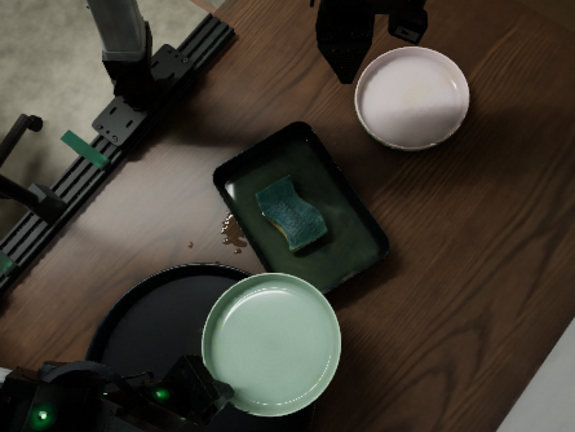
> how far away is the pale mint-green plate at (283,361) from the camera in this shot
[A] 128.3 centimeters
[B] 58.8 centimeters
B
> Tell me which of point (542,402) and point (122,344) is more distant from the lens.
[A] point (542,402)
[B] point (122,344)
B
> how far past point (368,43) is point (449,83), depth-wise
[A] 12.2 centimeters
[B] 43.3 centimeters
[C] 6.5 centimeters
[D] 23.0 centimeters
D
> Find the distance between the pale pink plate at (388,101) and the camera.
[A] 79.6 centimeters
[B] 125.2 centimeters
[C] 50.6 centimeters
A
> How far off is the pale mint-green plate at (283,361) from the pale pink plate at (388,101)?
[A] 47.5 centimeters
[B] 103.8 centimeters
A
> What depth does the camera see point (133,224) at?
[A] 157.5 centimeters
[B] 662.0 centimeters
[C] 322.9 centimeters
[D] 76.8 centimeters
D
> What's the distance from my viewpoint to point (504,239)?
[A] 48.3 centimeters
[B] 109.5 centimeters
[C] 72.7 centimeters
C
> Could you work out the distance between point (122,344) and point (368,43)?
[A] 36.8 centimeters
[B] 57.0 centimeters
B
